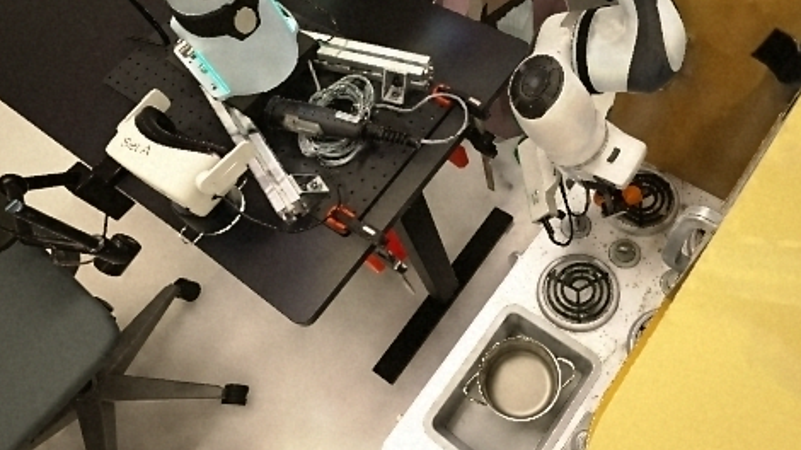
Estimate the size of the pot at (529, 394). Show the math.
Actual size ≈ 13.8 cm
Edges: (497, 414), (543, 345)
Size in pixels = √((543 - 497)² + (414 - 345)²) = 83 px
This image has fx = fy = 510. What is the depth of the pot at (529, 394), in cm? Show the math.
Distance = focal length · actual size / size in pixels = 510 · 13.8 / 83 = 84.8 cm
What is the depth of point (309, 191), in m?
0.75
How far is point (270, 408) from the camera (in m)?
1.39
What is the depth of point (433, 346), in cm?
140.9
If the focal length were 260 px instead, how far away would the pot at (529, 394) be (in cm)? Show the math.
Distance = focal length · actual size / size in pixels = 260 · 13.8 / 83 = 43.2 cm
